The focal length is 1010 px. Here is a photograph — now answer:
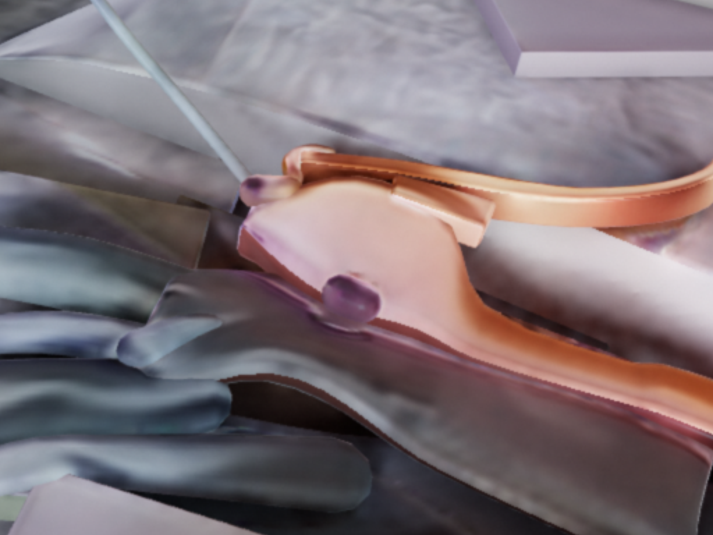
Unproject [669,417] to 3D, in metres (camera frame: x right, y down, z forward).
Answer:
(0.078, 0.037, 0.251)

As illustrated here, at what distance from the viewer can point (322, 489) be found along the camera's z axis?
220 millimetres

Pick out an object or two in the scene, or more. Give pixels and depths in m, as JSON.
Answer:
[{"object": "grey glove", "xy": [561, 470], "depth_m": 0.232}, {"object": "mauve-grey rectangular slab", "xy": [535, 28], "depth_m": 0.329}]

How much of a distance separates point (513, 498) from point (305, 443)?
0.160 feet

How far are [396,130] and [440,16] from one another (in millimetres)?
60

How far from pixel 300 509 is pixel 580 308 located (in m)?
0.125

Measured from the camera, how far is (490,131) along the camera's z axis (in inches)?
12.05

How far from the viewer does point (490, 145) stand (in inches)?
11.94

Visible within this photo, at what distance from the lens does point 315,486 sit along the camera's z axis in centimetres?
22.0

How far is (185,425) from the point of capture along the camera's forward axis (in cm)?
22.0

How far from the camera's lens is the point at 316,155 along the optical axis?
28.3 cm

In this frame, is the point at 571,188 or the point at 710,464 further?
the point at 571,188

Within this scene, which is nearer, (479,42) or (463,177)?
(463,177)

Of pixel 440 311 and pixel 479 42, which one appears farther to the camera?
pixel 479 42

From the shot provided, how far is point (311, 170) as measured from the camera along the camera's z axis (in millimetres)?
280

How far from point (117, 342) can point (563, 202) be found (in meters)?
0.126

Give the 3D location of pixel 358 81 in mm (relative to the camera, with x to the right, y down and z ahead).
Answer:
(0, -57, 318)

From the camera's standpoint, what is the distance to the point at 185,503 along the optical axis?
8.57 inches
